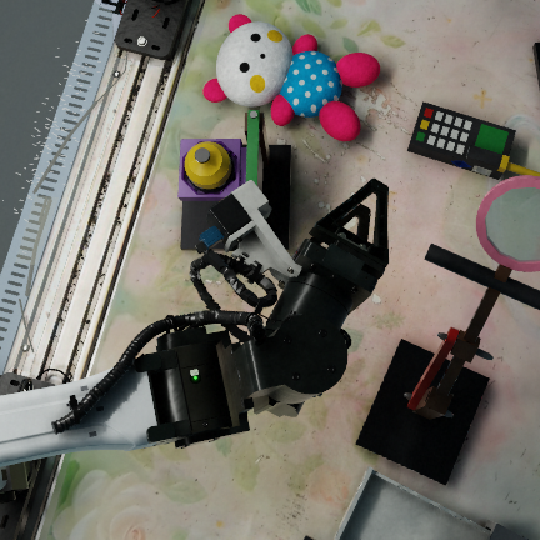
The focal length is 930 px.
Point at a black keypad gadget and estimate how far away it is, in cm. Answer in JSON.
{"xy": [435, 128], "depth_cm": 111.9}
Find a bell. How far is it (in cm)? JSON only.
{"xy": [206, 178], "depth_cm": 97.9}
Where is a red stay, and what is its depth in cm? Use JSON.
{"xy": [415, 400], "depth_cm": 100.7}
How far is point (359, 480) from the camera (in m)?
1.056
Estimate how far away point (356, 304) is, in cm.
77.3
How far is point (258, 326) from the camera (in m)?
0.640
